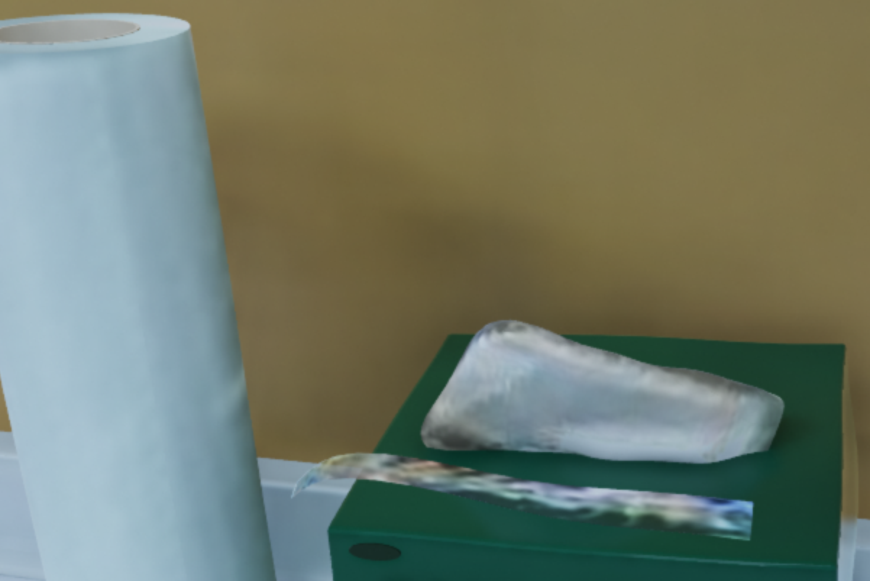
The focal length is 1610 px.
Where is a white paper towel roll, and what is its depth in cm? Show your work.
Pixel: (107, 245)
Edge pixels: (11, 431), (245, 380)
Size in the image = sqrt((245 - 11)^2 + (431 - 380)^2) = 239 px
Actual size: about 6.2 cm
Depth = focal length * actual size / size in the image = 1610 * 6.2 / 239 = 41.8 cm
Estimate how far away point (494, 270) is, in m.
0.501
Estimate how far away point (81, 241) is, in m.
0.387
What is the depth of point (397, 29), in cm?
47.8
